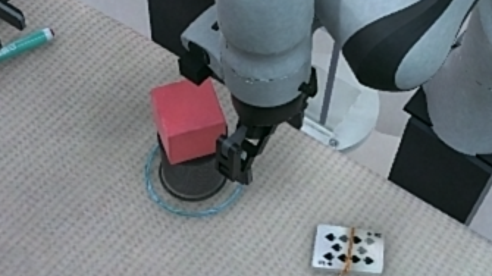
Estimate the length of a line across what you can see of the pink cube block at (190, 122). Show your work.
True size ≈ 9.4 cm
Endpoints: (178, 81), (200, 156)
Size in the image = sqrt((200 - 178)^2 + (156 - 81)^2) = 78 px
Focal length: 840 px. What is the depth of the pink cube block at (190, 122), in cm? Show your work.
Depth = focal length * true size / size in the image = 840 * 9.4 / 78 = 101.2 cm
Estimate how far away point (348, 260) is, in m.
1.043
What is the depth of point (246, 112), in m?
0.845
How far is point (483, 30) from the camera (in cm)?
101.8
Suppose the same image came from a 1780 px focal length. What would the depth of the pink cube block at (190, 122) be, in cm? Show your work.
Depth = focal length * true size / size in the image = 1780 * 9.4 / 78 = 214.5 cm
